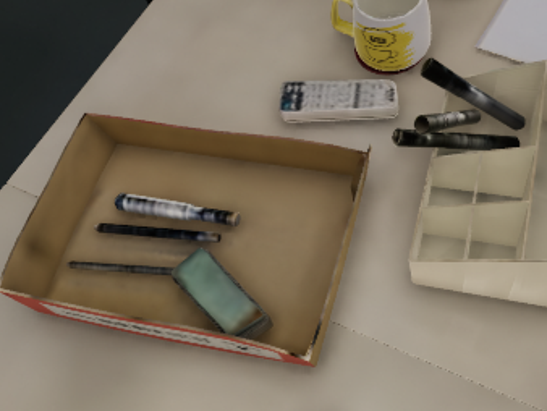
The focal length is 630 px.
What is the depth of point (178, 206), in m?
0.706
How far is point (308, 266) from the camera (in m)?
0.669
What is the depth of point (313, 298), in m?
0.651
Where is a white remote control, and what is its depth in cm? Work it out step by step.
Pixel: (316, 94)
Opposite edges: (278, 102), (397, 98)
Span in pixels = √((397 − 278)² + (102 − 98)²) = 119 px
Physical span ≈ 14.2 cm
Distance = focal length × physical span ÷ span in pixels = 630 × 14.2 ÷ 119 = 75.2 cm
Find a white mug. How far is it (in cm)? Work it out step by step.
Pixel: (377, 34)
Opposite edges: (354, 37), (426, 3)
Span in pixels = √((426 − 354)² + (37 − 3)²) = 80 px
Physical span ≈ 9.3 cm
Distance = focal length × physical span ÷ span in pixels = 630 × 9.3 ÷ 80 = 73.2 cm
